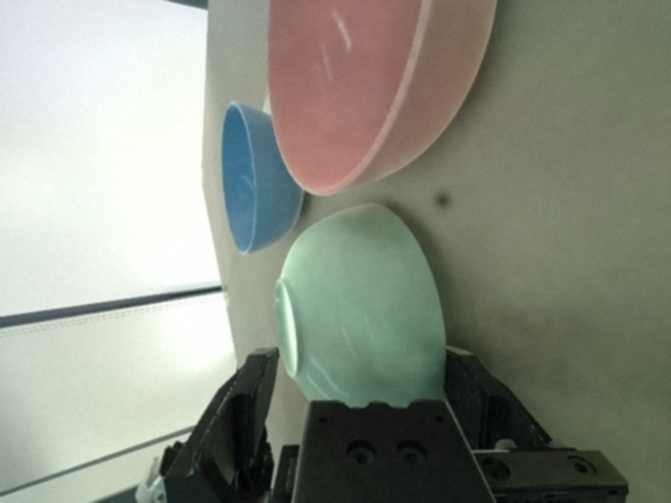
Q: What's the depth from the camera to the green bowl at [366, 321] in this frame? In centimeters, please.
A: 13.8 cm.
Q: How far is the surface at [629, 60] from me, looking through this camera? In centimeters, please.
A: 9.1 cm.
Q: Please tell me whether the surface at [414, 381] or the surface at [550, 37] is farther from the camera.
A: The surface at [414, 381].
